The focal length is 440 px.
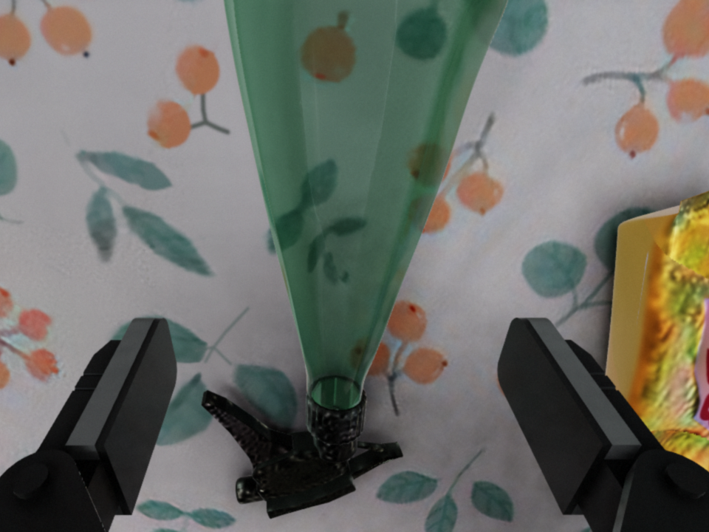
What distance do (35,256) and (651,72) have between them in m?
0.31

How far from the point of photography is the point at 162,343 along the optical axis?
0.10m

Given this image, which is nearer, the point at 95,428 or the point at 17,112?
the point at 95,428

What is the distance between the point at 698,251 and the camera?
19.0 cm

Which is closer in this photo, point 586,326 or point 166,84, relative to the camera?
point 166,84

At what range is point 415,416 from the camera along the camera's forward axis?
0.25m

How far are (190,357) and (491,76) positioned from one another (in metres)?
0.21

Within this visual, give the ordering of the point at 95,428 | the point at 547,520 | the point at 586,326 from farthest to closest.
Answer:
the point at 547,520
the point at 586,326
the point at 95,428

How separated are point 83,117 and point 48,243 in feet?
0.22

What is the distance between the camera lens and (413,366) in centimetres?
24.1

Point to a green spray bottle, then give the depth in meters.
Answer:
(329, 173), 0.142 meters

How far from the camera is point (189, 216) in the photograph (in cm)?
21.2

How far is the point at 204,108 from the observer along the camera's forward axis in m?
0.20

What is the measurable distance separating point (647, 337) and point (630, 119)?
0.10m

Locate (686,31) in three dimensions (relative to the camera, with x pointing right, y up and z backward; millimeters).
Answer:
(150, 107, -217)

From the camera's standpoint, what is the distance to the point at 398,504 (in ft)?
0.86

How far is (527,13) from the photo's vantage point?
208mm

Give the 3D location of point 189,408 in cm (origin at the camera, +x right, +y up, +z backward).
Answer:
(-9.3, -7.9, -23.5)
